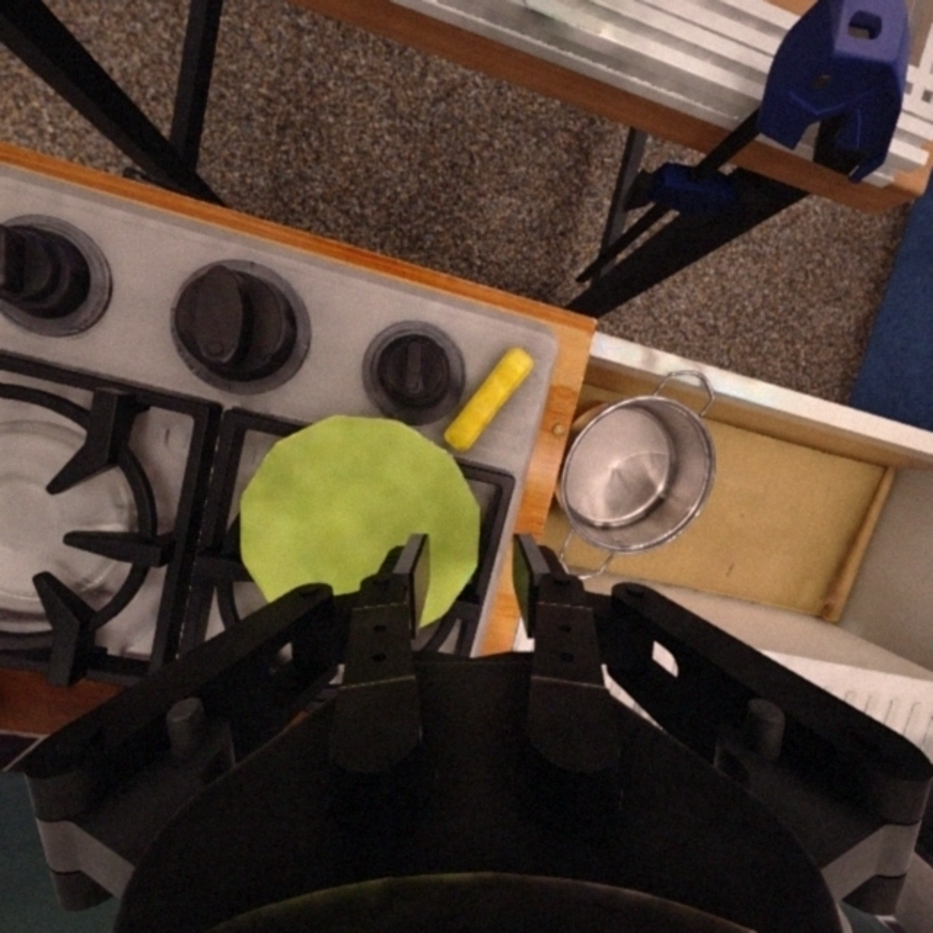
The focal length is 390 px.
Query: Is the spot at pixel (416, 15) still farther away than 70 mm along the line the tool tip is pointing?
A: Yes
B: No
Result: A: Yes
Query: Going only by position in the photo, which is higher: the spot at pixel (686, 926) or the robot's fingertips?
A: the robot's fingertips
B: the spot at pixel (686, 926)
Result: A: the robot's fingertips
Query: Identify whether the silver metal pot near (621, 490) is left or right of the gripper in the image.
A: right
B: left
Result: A: right
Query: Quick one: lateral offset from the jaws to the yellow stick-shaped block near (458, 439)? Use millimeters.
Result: Left: 6 mm.
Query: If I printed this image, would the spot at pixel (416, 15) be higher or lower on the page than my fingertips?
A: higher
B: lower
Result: A: higher
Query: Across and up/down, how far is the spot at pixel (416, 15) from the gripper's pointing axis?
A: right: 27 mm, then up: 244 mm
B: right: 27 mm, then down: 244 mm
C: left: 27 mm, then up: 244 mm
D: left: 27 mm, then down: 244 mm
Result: C: left: 27 mm, then up: 244 mm
